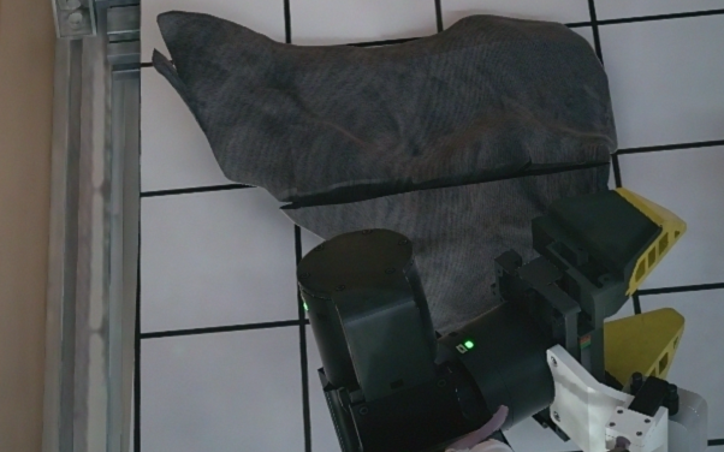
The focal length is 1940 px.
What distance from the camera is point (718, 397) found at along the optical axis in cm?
111.6

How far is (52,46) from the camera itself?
1348 mm

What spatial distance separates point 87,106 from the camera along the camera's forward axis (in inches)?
51.76

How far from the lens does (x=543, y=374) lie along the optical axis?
96.2cm

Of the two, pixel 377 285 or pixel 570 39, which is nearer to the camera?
pixel 377 285

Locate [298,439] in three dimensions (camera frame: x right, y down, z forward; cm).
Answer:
(-3.7, 12.4, 112.3)

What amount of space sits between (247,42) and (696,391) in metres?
0.348

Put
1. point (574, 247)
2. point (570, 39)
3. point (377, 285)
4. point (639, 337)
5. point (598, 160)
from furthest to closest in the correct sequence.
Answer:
point (570, 39), point (598, 160), point (639, 337), point (574, 247), point (377, 285)

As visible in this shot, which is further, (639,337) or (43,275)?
(43,275)

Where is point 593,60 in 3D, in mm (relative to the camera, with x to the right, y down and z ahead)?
(145, -103, 1210)

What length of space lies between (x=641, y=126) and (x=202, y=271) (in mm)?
289

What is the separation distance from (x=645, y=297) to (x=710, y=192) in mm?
84

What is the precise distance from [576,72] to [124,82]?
321mm

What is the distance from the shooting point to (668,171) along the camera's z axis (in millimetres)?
1196

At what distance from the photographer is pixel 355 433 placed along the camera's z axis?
94.0 centimetres

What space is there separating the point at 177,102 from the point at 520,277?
1.201ft

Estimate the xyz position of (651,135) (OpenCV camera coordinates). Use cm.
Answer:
(18.1, -5.7, 121.0)

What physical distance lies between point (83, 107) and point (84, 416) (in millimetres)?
232

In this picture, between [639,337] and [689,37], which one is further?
[689,37]

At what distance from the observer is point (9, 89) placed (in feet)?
3.931

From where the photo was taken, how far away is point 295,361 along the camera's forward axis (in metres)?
1.149

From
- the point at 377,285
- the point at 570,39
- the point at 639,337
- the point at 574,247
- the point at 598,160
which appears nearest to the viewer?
the point at 377,285

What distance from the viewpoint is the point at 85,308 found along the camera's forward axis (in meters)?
1.235
